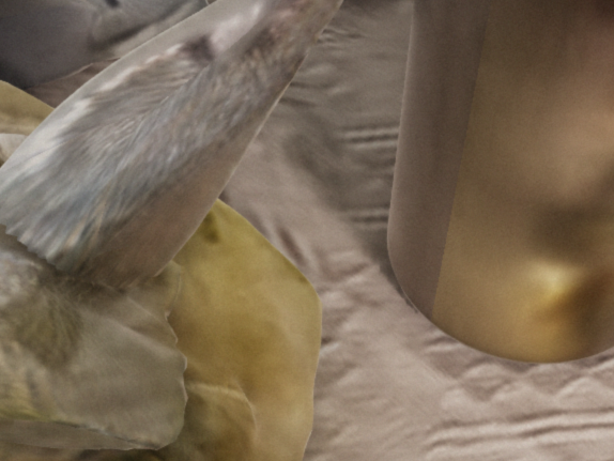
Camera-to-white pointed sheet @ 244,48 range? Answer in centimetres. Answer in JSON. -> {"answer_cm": 37.9}
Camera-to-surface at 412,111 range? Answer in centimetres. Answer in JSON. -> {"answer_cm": 43.4}
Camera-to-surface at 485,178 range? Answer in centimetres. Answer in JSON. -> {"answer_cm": 41.7}
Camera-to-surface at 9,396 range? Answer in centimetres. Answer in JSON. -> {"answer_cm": 36.4}
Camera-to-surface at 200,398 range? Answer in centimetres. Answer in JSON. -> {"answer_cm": 39.0}
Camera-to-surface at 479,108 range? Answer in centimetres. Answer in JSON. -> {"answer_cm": 40.3}
